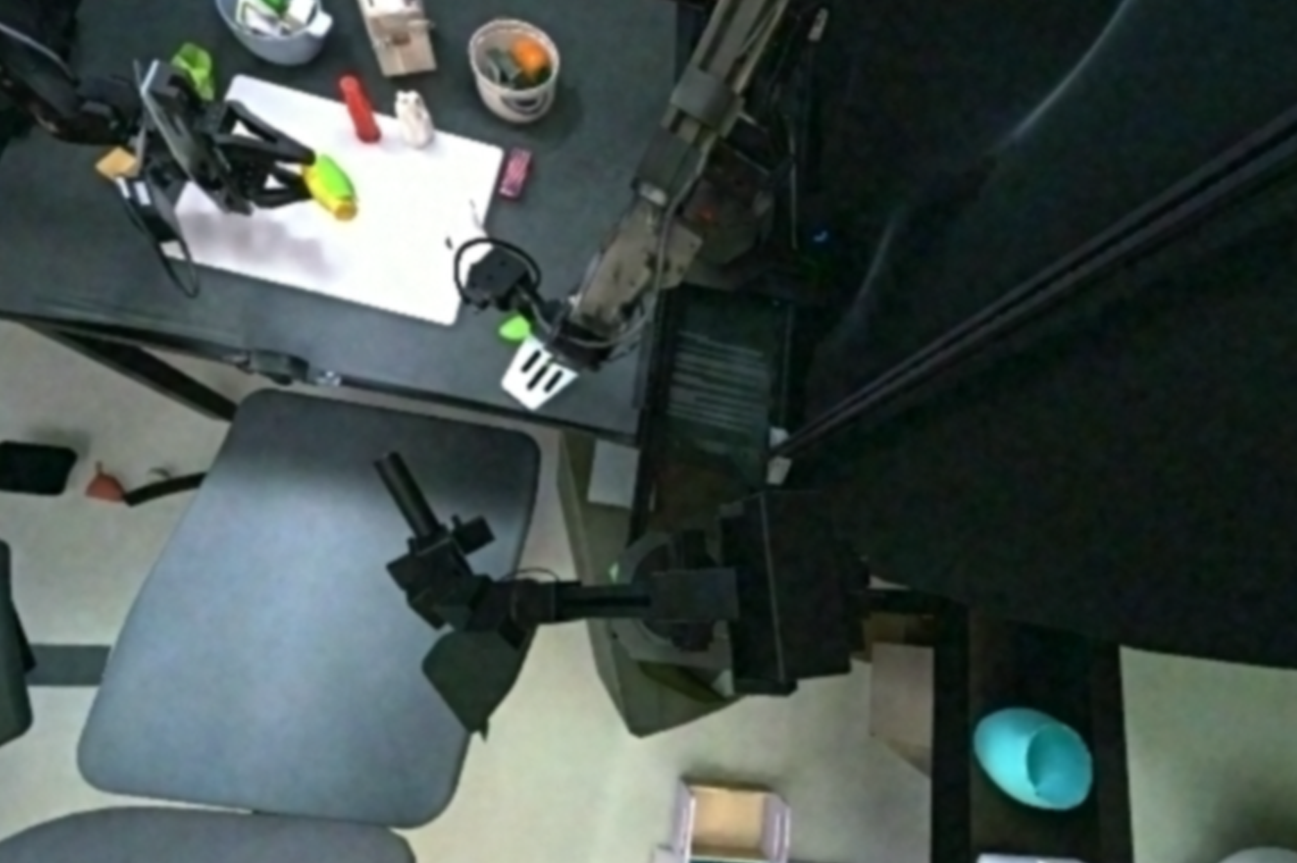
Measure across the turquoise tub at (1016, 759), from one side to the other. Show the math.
Real span ~ 10.3 cm
Opposite edges: (1013, 796), (1053, 717)
Apparent span = sqrt((1053 - 1013)**2 + (796 - 717)**2) = 89 px
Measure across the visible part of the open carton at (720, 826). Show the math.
Real span ~ 27.3 cm
Opposite edges: (672, 823), (787, 831)
Apparent span = sqrt((787 - 672)**2 + (831 - 823)**2) = 115 px
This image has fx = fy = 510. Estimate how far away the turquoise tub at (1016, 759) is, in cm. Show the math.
Distance from the camera = focal length * real span / apparent span = 510 * 10.3 / 89 = 59.0 cm
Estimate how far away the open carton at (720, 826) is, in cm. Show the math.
Distance from the camera = focal length * real span / apparent span = 510 * 27.3 / 115 = 121.1 cm
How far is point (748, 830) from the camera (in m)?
1.306
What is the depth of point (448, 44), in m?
0.749
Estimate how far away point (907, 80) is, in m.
0.607
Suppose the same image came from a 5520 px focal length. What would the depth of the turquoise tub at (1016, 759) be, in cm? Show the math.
Distance from the camera = focal length * real span / apparent span = 5520 * 10.3 / 89 = 638.8 cm
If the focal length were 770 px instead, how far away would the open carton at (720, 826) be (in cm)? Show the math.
Distance from the camera = focal length * real span / apparent span = 770 * 27.3 / 115 = 182.8 cm
